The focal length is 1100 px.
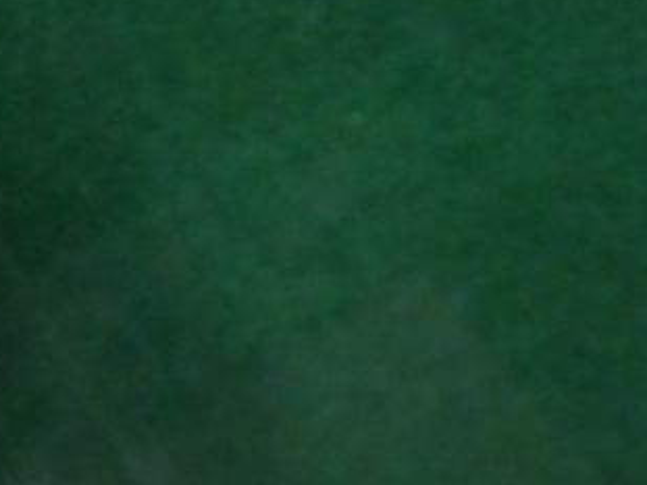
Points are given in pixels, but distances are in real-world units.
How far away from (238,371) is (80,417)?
0.030m

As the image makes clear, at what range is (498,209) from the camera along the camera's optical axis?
22.2 centimetres

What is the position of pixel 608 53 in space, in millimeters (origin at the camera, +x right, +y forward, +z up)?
(63, 241, 42)

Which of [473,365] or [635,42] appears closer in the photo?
[473,365]

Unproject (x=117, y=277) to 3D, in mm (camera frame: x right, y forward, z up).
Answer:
(-40, 217, -7)

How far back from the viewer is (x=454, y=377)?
0.675ft

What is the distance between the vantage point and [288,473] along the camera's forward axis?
0.198m

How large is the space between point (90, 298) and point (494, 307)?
3.06 inches

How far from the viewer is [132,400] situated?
0.672 feet

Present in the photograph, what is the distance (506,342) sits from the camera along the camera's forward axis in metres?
0.209

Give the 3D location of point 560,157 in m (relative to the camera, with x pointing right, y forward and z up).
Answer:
(0.049, 0.228, 0.018)

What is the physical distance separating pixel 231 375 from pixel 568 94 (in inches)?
3.71

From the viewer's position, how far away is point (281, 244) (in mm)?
220

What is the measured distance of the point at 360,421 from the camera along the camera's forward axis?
0.202m

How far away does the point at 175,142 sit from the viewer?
23.1 centimetres

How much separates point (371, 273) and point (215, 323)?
0.032 metres

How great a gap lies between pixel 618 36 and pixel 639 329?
0.071 m

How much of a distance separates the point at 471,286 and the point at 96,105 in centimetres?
8.8

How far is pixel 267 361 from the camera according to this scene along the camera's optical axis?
0.208m
